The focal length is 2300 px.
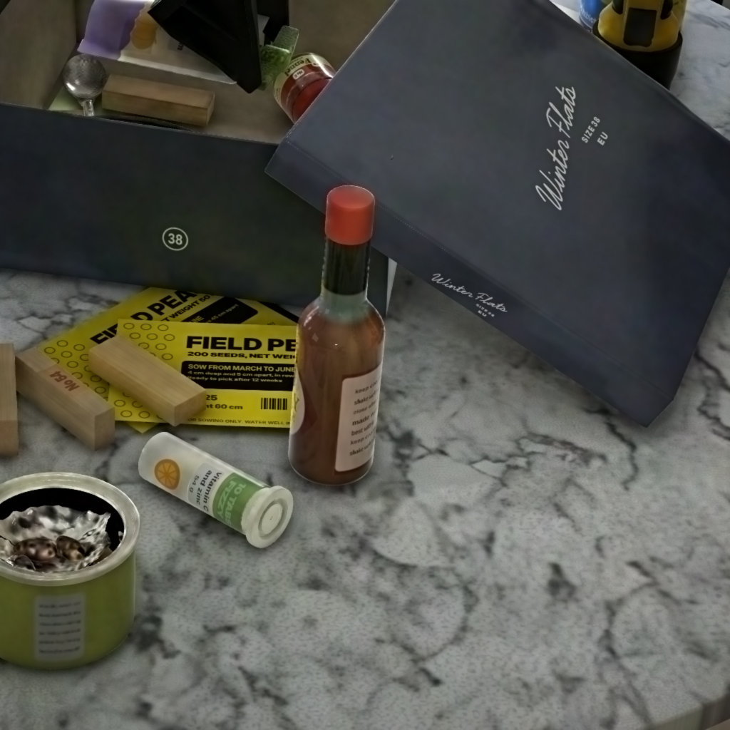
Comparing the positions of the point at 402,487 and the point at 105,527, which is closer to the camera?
the point at 105,527

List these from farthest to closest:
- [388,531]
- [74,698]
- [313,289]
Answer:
1. [313,289]
2. [388,531]
3. [74,698]

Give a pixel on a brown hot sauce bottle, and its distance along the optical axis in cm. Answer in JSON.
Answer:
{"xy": [336, 404], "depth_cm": 125.9}

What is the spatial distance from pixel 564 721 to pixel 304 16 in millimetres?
677

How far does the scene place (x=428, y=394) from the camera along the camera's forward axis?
4.512 ft

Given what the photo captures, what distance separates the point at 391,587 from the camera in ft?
4.040

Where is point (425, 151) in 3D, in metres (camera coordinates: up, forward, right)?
(0.129, 1.385, 0.037)

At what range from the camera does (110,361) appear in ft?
4.410

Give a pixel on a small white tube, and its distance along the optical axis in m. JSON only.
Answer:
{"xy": [183, 474], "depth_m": 1.256}

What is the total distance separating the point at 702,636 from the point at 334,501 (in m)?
0.218

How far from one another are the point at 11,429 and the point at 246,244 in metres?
0.209

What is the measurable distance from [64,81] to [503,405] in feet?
1.477

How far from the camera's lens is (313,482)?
1.299 metres

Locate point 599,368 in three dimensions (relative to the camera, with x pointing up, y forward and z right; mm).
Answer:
(-2, 1340, 137)

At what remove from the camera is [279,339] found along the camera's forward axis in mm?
1400

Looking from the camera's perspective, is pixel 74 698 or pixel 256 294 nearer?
pixel 74 698

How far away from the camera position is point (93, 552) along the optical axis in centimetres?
116.9

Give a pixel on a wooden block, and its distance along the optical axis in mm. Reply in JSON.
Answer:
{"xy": [146, 370], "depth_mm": 1340}

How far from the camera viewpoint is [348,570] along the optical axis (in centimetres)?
124.0

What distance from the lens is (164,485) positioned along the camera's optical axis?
1.267m
